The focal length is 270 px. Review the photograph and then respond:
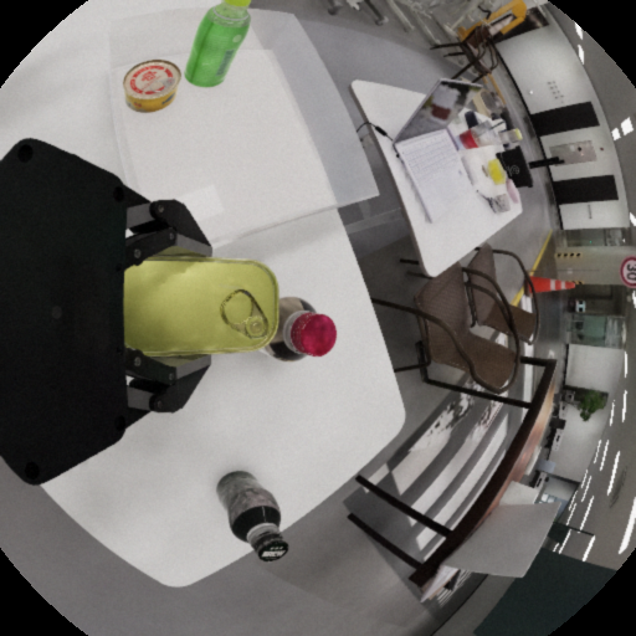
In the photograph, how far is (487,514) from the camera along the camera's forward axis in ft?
1.967

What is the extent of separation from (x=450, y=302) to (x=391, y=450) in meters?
1.109

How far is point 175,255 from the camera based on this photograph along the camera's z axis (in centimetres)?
13.4

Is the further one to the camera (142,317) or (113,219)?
(142,317)

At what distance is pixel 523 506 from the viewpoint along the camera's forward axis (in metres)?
0.532

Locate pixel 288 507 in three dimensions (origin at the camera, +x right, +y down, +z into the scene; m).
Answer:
(-0.048, 0.312, 0.368)

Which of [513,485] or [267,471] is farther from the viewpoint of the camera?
[513,485]

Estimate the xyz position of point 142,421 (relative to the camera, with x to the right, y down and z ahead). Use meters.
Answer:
(-0.207, 0.122, 0.255)

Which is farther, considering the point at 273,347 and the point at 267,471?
the point at 267,471

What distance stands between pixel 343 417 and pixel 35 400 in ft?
1.372

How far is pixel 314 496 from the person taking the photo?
1.293ft

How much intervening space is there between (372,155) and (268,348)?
5.286 feet

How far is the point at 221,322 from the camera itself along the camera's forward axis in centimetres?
15.4

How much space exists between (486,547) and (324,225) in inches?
34.13

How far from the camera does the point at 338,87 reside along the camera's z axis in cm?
127.4

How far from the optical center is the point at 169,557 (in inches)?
10.12

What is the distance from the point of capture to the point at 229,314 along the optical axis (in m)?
0.156
